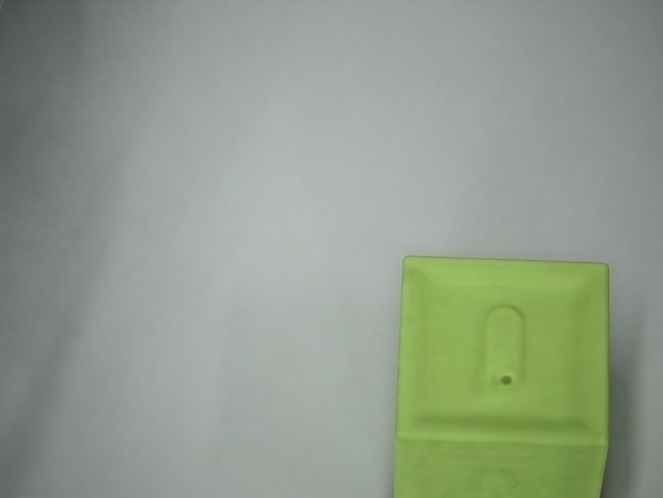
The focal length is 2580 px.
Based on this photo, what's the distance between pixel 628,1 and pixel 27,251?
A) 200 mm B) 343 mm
A) 200 mm
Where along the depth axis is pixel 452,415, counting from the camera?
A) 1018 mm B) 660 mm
B) 660 mm
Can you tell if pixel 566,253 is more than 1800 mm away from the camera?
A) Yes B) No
B) No
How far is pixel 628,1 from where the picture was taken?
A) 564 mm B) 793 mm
B) 793 mm
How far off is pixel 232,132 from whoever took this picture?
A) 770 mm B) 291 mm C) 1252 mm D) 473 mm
A) 770 mm
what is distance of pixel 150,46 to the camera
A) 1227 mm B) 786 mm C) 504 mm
B) 786 mm
